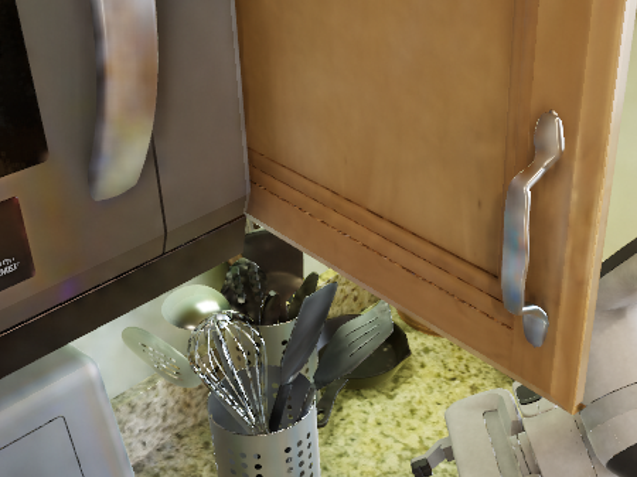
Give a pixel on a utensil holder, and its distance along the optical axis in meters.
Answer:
[238,476], 0.961 meters

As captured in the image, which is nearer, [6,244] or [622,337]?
[6,244]

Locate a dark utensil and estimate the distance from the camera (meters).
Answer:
(251, 288), 1.053 meters

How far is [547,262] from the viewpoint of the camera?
16.53 inches

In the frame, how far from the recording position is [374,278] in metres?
0.543

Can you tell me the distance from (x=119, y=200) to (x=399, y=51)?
7.13 inches

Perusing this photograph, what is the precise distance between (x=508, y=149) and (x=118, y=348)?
30.61 inches

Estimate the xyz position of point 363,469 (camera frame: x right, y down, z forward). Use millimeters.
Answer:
(57, 295, 1119)

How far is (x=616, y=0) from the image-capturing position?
0.347 m

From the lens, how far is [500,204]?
0.447 metres

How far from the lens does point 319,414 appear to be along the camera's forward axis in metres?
1.179

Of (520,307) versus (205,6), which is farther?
(205,6)

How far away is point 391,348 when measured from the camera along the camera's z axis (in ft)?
4.359

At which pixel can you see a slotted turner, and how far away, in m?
[331,358], 0.957 m

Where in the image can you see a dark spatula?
[297, 354]

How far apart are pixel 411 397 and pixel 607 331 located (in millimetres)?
557

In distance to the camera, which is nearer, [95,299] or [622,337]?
[95,299]

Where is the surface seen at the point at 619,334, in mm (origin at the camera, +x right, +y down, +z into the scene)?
(247, 79, 706)

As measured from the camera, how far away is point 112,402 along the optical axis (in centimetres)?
111.1

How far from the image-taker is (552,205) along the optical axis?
0.404 m

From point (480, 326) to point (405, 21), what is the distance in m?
0.166
